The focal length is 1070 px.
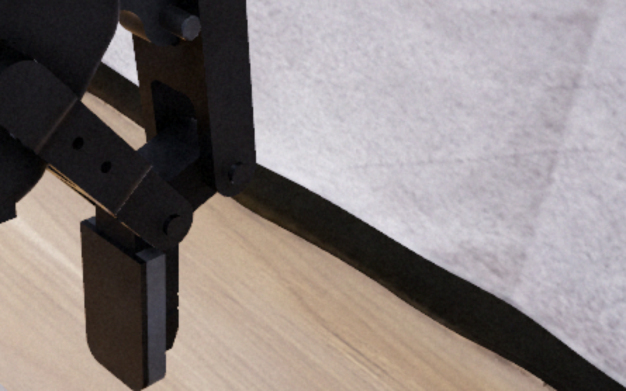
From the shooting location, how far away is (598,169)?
51.3 cm

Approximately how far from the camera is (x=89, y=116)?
190 millimetres

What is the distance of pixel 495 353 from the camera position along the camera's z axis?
0.64 metres

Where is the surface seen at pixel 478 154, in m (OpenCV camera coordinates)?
(0.086, -0.022, 0.558)

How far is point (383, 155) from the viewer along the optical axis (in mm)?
605

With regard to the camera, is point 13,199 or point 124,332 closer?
point 13,199

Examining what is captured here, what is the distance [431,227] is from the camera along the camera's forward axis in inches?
23.51

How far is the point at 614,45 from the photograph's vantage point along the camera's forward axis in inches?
19.24

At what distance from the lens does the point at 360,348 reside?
62.7 cm

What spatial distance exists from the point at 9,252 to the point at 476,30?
0.31 m

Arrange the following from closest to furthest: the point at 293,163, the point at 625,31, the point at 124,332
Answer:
1. the point at 124,332
2. the point at 625,31
3. the point at 293,163

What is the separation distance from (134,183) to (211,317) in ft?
1.42

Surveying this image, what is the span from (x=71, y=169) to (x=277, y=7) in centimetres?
43.8

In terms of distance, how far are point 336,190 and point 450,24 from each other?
0.14m

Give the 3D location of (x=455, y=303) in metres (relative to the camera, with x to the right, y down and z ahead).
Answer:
(0.087, 0.066, 0.654)

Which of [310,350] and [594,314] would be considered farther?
[310,350]

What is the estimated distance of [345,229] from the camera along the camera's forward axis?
699mm

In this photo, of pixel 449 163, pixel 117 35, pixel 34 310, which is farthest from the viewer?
pixel 117 35

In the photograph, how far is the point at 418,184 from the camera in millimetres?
593

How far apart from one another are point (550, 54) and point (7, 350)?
1.069 feet

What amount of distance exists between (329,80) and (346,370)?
0.545 ft

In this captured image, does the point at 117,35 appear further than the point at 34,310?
Yes

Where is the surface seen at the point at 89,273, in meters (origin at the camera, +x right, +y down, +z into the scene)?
(-0.051, 0.018, 0.242)
